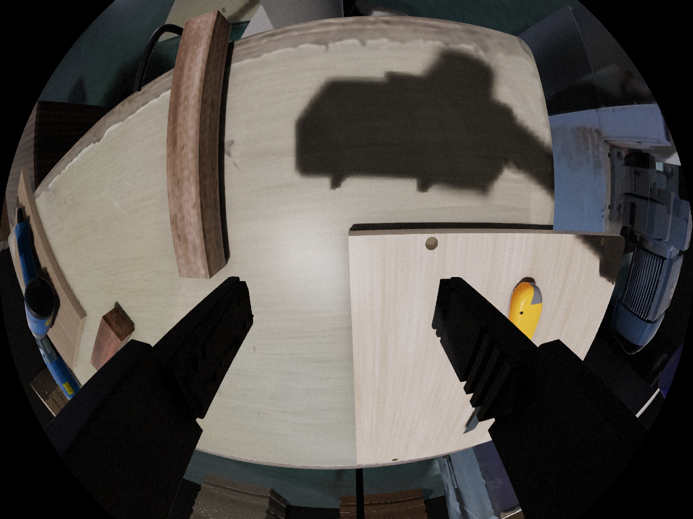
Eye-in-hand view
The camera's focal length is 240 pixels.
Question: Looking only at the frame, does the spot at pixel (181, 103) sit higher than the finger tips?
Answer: Yes

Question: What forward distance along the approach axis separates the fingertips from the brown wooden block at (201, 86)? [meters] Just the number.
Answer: 0.085

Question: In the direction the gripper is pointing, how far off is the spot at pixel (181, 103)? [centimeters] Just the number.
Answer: 8.5

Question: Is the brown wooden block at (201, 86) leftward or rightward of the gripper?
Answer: left

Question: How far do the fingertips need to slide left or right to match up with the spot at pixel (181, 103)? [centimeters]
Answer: left 11.3

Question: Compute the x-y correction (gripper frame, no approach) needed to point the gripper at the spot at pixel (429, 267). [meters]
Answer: right 0.061 / down 0.026

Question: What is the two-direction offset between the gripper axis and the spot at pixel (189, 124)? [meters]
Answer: left 0.105 / up 0.081

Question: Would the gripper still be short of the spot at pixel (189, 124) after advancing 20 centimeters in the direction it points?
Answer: No

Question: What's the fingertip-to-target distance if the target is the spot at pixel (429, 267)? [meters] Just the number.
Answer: 0.115

